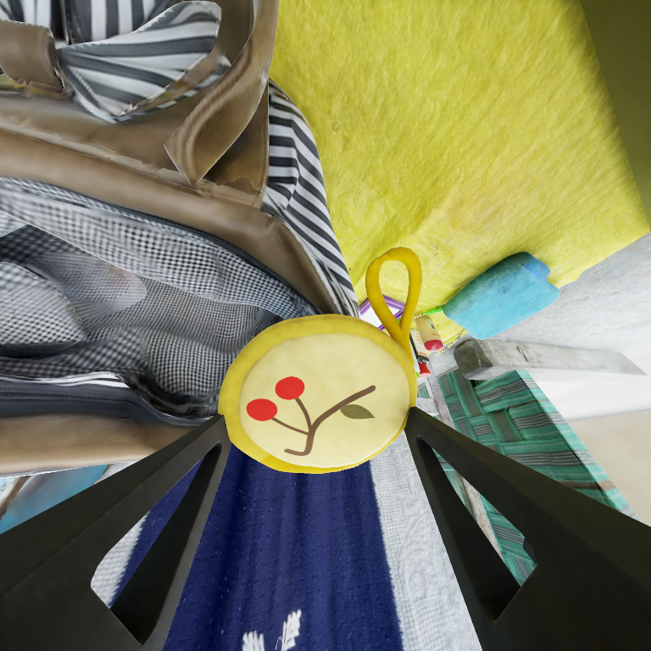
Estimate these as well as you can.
How far does the point at (172, 322) lie from the point of view of this shot?
19 cm.
Out of the blue towel near (498, 308) and the point at (457, 336), which one is the farther away?
The point at (457, 336).
Which one's nearer, the grey wooden plank near (560, 363) or the round pouch near (291, 368)?
The round pouch.
